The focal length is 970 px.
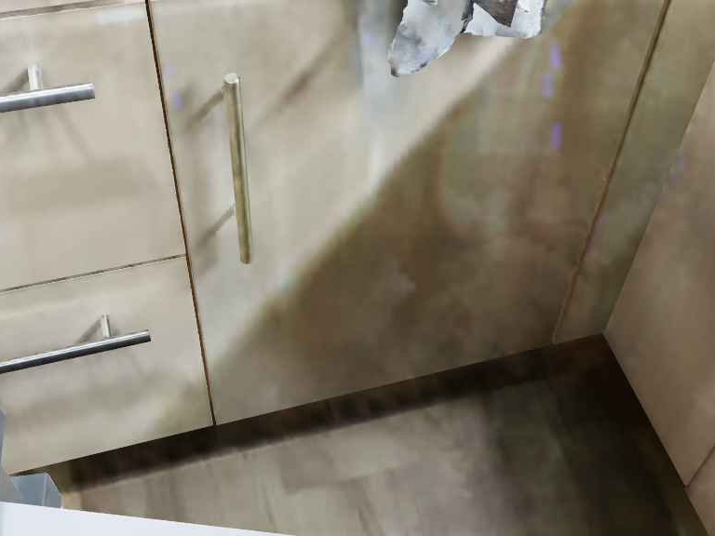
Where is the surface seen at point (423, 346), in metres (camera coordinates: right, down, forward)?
(0.077, 0.092, 1.122)

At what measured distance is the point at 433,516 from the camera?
1179 millimetres

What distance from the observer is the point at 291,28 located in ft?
2.365

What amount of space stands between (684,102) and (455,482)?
1.814 feet

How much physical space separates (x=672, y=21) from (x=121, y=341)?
56.9 cm

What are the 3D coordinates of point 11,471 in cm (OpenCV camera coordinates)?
(-37.8, 22.2, 107.3)

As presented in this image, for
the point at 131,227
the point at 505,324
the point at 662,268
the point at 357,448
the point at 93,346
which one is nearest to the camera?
the point at 131,227

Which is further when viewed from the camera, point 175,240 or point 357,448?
point 357,448

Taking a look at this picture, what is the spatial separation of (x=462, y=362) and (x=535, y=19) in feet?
1.769

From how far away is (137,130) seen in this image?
755 millimetres

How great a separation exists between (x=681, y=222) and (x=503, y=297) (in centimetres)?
21.4

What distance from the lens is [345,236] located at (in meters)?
0.927

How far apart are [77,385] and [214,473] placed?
0.277 metres

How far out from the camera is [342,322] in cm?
103.6

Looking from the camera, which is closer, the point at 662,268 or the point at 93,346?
the point at 93,346

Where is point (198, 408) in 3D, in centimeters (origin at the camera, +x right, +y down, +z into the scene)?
(-17.7, 15.7, 108.6)

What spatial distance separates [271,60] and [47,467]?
2.258 feet

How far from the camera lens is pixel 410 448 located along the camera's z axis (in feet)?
4.053

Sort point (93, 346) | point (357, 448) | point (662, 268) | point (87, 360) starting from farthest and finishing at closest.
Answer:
point (357, 448), point (662, 268), point (87, 360), point (93, 346)

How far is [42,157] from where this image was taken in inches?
29.48

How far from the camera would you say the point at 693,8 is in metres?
0.823

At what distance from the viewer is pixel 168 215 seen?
0.836m

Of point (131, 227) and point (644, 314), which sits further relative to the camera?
point (644, 314)
